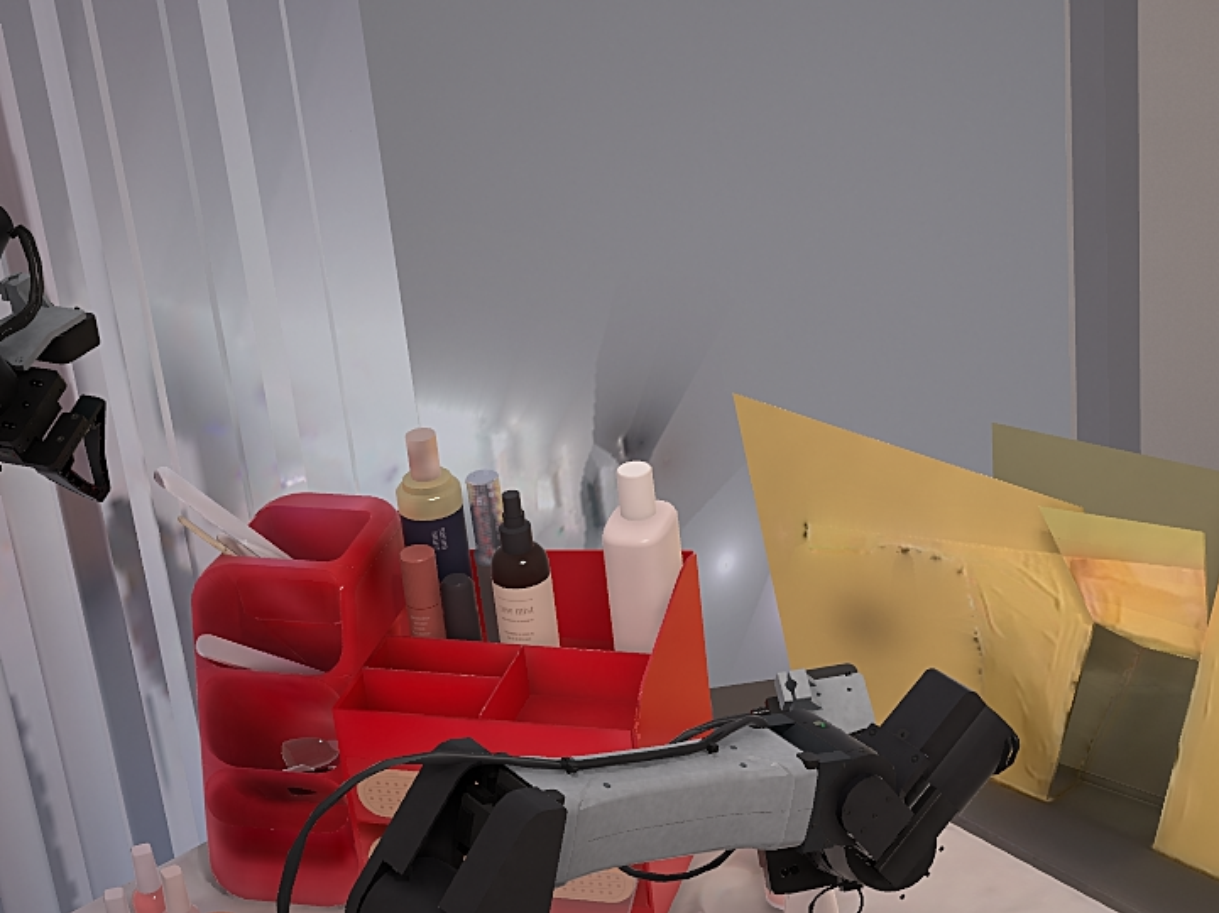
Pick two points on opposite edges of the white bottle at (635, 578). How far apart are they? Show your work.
Physical size ≈ 5.3 cm
Opposite edges: (607, 582), (679, 574)
Size in the image = √((679 − 607)² + (582 − 574)²) = 72 px
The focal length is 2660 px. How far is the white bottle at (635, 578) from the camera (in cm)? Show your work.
Distance from the camera = focal length × physical size / size in the image = 2660 × 5.3 / 72 = 195.8 cm
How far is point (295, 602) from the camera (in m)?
1.94
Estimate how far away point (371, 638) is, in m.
1.93
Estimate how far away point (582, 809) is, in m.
1.37
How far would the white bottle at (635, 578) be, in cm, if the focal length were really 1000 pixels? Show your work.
Distance from the camera = focal length × physical size / size in the image = 1000 × 5.3 / 72 = 73.6 cm
